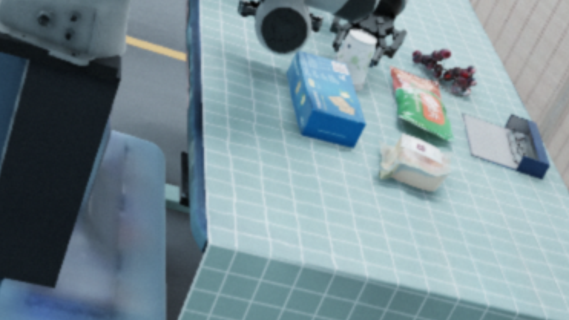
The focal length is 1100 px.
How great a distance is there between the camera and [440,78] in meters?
2.137

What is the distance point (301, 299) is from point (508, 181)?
0.557m

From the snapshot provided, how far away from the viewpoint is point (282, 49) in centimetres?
164.6

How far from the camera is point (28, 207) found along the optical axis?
1.828 m

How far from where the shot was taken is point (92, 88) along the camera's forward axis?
1720 mm

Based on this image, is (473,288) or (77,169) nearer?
(473,288)

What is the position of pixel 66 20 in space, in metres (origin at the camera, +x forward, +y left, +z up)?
(1.661, 0.328, 0.210)

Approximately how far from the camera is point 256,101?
180.5 cm

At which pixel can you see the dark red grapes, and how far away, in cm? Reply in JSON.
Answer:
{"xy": [462, 86], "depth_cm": 211.6}

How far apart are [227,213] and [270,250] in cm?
8.4

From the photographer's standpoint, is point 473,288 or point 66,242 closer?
point 473,288

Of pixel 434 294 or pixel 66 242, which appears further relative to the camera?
pixel 66 242

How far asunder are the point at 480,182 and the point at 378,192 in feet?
0.783

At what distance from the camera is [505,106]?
85.07 inches

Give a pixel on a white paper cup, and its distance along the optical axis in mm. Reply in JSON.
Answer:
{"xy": [359, 40], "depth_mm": 1926}

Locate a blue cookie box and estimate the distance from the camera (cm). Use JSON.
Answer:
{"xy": [339, 111], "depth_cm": 176.9}

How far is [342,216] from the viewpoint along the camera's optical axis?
5.249 ft

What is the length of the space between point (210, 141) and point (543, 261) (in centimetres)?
54.6

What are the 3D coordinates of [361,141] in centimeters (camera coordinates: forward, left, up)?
(182.1, -12.7, 3.0)

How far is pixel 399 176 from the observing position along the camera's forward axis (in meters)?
1.742
